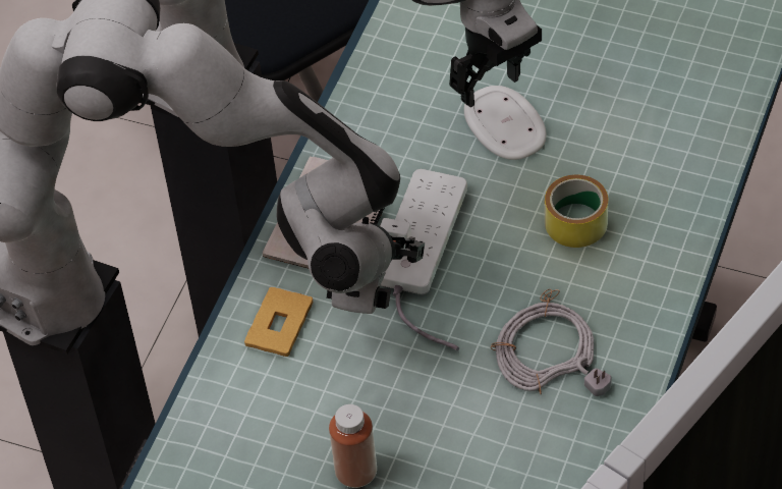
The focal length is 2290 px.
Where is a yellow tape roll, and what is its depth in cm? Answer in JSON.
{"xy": [584, 185], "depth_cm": 360.5}
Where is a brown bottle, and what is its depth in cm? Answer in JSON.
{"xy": [354, 466], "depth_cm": 329.2}
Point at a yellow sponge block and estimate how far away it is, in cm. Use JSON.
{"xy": [273, 303], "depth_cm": 354.5}
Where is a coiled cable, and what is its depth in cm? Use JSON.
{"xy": [592, 382], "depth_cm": 341.4}
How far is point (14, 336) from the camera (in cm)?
358.6
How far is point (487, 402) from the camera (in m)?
3.424
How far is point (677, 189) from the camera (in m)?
3.653
